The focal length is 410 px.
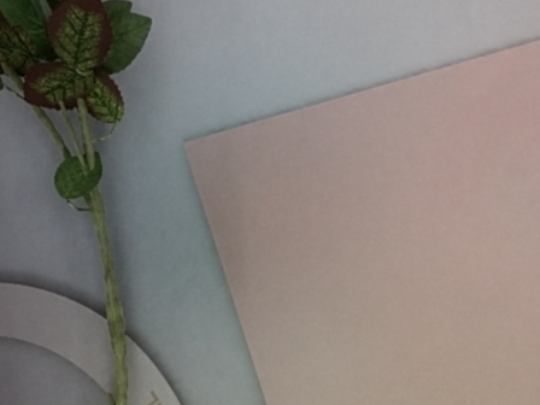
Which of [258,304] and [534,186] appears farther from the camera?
[534,186]

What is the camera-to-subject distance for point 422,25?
251 millimetres

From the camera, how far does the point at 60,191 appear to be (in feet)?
0.603

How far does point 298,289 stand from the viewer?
0.718 feet

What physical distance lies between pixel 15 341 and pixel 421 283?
213 mm

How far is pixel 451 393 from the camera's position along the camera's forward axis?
220mm

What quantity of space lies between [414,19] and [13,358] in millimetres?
292

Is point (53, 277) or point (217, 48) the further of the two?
point (217, 48)

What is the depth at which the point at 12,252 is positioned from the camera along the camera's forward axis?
0.688 ft

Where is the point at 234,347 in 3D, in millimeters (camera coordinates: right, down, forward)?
(-19, 76, 215)

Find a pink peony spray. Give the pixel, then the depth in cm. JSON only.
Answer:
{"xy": [43, 42], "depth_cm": 18.7}

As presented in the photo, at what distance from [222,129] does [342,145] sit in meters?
0.069

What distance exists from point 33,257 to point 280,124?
14.7 cm

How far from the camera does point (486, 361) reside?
0.225 metres

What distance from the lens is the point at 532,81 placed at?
251 mm

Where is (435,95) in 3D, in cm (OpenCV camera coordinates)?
(10.0, -6.4, 24.3)

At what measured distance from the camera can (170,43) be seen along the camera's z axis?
0.765 feet

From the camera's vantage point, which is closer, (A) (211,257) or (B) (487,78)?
(A) (211,257)
